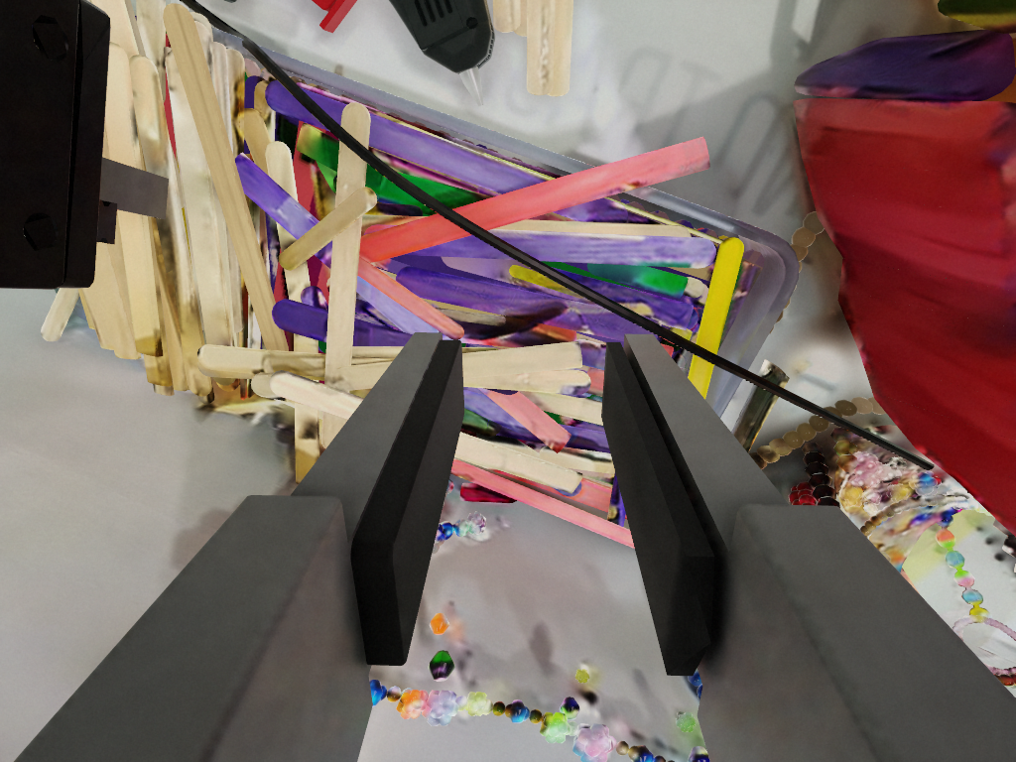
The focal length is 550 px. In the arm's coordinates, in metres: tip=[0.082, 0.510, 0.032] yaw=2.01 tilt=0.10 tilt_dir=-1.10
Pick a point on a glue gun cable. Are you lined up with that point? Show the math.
Glue gun cable: pixel (641, 320)
Where the gripper would land: (567, 238)
Error right in the picture ≈ 0.027 m
Error up in the picture ≈ -0.027 m
Picture right, in the arm's axes = (cos(yaw), sin(yaw)) = (cos(2.01), sin(2.01)) = (-0.425, 0.905)
Picture up, in the arm's axes = (-sin(yaw), cos(yaw)) = (-0.905, -0.425)
Move = error right × picture right + error up × picture up = 0.027 × (-0.425, 0.905) + (-0.027) × (-0.905, -0.425) = (0.013, 0.036) m
New position = tip + move = (0.082, 0.510) + (0.013, 0.036) = (0.095, 0.546) m
Distance to move = √(0.013² + 0.036²) = 0.038 m
Lined up (within 0.02 m)? 0.038 ≥ 0.02, so no
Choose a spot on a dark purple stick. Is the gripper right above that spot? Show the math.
Dark purple stick: pixel (306, 316)
Where the gripper would land: (567, 238)
Error right in the picture ≈ -0.099 m
Error up in the picture ≈ -0.031 m
Picture right, in the arm's axes = (cos(yaw), sin(yaw)) = (cos(2.01), sin(2.01)) = (-0.425, 0.905)
Picture up, in the arm's axes = (-sin(yaw), cos(yaw)) = (-0.905, -0.425)
Move = error right × picture right + error up × picture up = -0.099 × (-0.425, 0.905) + (-0.031) × (-0.905, -0.425) = (0.070, -0.076) m
New position = tip + move = (0.082, 0.510) + (0.070, -0.076) = (0.152, 0.434) m
Distance to move = √(0.070² + (-0.076)²) = 0.103 m
Lined up (within 0.02 m)? 0.103 ≥ 0.02, so no
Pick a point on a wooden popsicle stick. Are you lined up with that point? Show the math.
Wooden popsicle stick: pixel (220, 151)
Where the gripper would land: (567, 238)
Error right in the picture ≈ -0.118 m
Error up in the picture ≈ 0.028 m
Picture right, in the arm's axes = (cos(yaw), sin(yaw)) = (cos(2.01), sin(2.01)) = (-0.425, 0.905)
Picture up, in the arm's axes = (-sin(yaw), cos(yaw)) = (-0.905, -0.425)
Move = error right × picture right + error up × picture up = -0.118 × (-0.425, 0.905) + 0.028 × (-0.905, -0.425) = (0.025, -0.119) m
New position = tip + move = (0.082, 0.510) + (0.025, -0.119) = (0.107, 0.391) m
Distance to move = √(0.025² + (-0.119)²) = 0.122 m
Lined up (within 0.02 m)? 0.122 ≥ 0.02, so no
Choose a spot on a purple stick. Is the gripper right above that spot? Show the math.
Purple stick: pixel (299, 222)
Where the gripper would land: (567, 238)
Error right in the picture ≈ -0.096 m
Error up in the picture ≈ 0.004 m
Picture right, in the arm's axes = (cos(yaw), sin(yaw)) = (cos(2.01), sin(2.01)) = (-0.425, 0.905)
Picture up, in the arm's axes = (-sin(yaw), cos(yaw)) = (-0.905, -0.425)
Move = error right × picture right + error up × picture up = -0.096 × (-0.425, 0.905) + 0.004 × (-0.905, -0.425) = (0.037, -0.089) m
New position = tip + move = (0.082, 0.510) + (0.037, -0.089) = (0.119, 0.421) m
Distance to move = √(0.037² + (-0.089)²) = 0.096 m
Lined up (within 0.02 m)? 0.096 ≥ 0.02, so no
